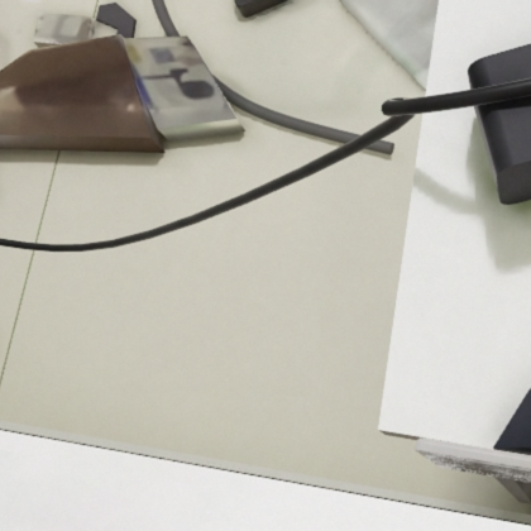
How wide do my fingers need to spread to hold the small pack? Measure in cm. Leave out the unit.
9
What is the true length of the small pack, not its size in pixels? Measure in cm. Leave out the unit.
15
